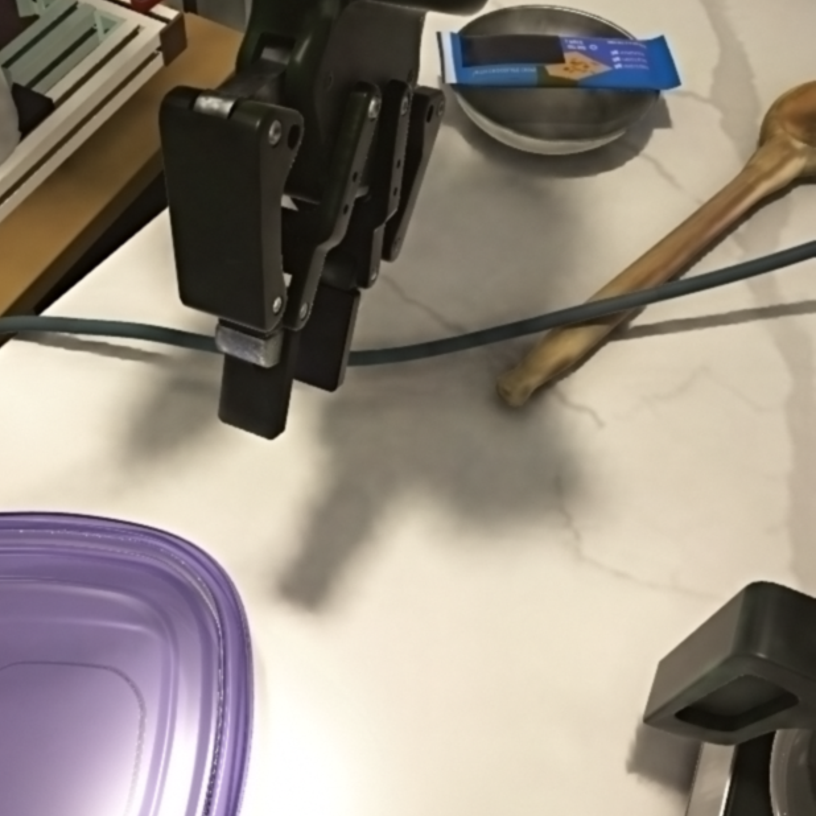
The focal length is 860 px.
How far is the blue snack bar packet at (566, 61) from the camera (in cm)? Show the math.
True size: about 14.6 cm
Opposite edges: (440, 60), (674, 63)
Apparent size = sqrt((674 - 440)^2 + (63 - 60)^2) = 234 px
Depth = focal length * true size / apparent size = 860 * 14.6 / 234 = 53.7 cm
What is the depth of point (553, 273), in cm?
49.5
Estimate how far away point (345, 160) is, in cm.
23.1
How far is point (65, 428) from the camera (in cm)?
44.1
